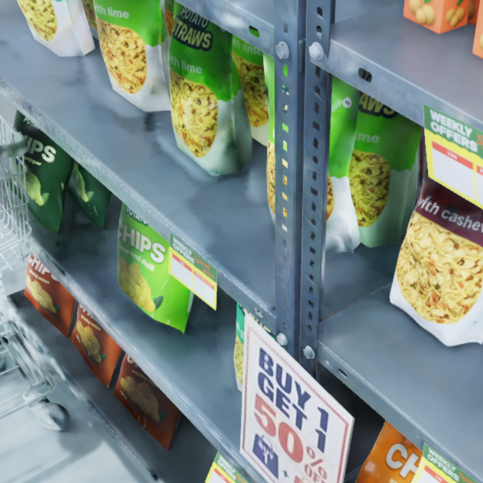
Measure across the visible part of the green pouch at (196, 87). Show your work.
Real size ≈ 10.9 cm
Endpoints: (170, 91), (240, 81)
Size in pixels = sqrt((240 - 170)^2 + (91 - 81)^2) = 71 px
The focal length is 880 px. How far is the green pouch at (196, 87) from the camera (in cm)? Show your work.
Distance = focal length * real size / size in pixels = 880 * 10.9 / 71 = 135.1 cm
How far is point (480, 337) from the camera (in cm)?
103.8
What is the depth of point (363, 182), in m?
1.15
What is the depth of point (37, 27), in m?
1.55
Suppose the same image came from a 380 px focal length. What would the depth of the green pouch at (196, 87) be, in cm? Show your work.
Distance = focal length * real size / size in pixels = 380 * 10.9 / 71 = 58.3 cm
